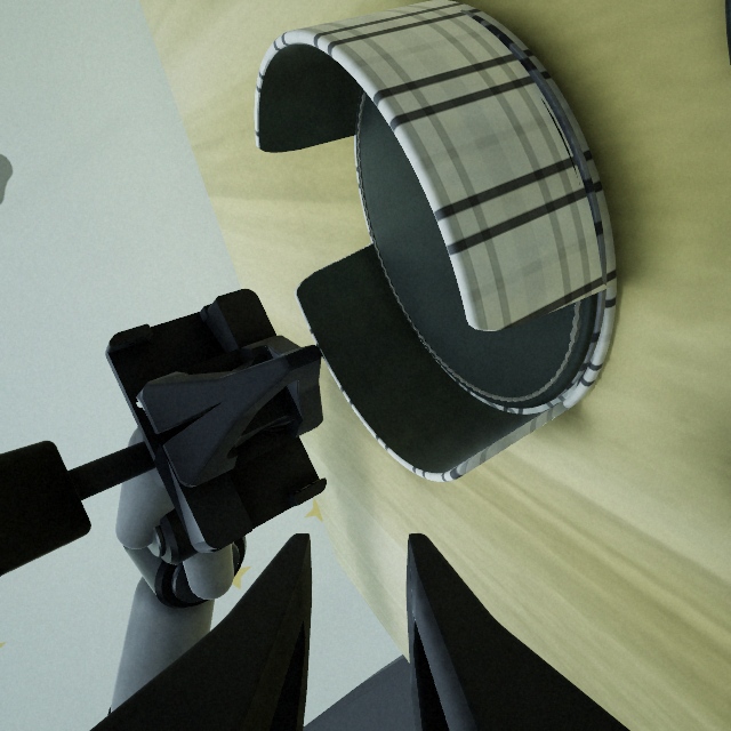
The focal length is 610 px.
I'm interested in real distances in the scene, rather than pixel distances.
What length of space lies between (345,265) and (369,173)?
0.036m

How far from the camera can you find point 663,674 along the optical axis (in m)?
0.168

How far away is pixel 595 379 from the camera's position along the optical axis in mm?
144

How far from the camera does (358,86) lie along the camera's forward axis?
18.2cm

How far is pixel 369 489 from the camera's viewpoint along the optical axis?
1.259 ft

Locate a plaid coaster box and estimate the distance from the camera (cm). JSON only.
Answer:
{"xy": [422, 63], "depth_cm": 11.3}

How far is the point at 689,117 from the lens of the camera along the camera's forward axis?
0.098 m

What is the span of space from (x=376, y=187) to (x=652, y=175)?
9.8 centimetres

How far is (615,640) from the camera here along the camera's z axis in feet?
0.604

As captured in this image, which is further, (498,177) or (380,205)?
(380,205)

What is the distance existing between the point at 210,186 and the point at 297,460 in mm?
253

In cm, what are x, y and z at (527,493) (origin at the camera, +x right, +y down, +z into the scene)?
(5.2, 4.1, 19.8)

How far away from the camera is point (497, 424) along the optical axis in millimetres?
176

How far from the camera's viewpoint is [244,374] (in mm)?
208

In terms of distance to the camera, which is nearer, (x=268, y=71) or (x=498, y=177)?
(x=498, y=177)

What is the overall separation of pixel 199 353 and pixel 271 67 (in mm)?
160

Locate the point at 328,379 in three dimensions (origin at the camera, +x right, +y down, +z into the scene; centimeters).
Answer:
(-2.2, 0.9, 36.8)

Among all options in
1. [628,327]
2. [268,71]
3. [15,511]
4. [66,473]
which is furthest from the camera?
[66,473]
